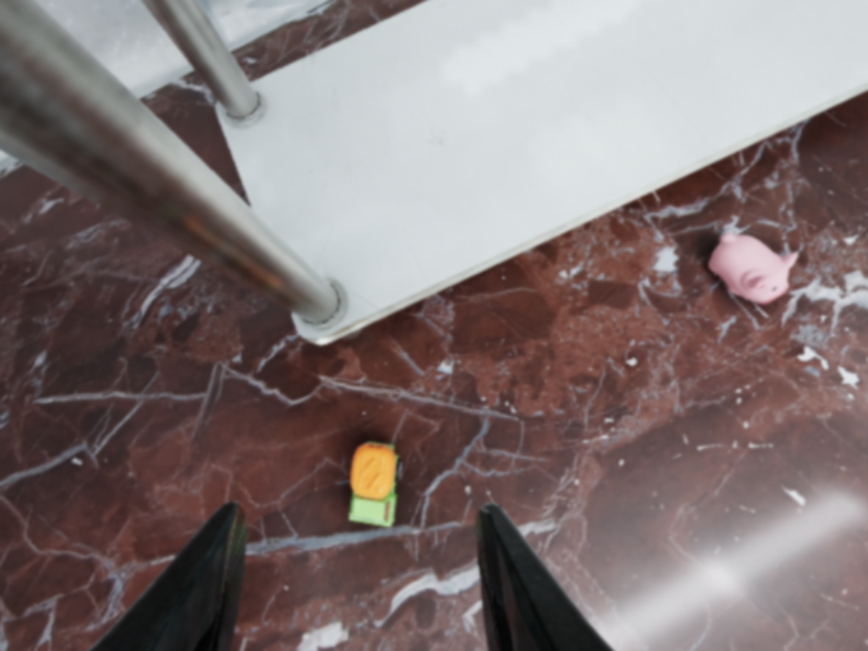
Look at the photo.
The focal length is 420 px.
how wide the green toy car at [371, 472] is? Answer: 2.6 centimeters
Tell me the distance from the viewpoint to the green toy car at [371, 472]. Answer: 25.0 centimeters
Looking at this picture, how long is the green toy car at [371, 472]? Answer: 4.8 centimeters
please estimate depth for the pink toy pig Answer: 25.8 centimeters
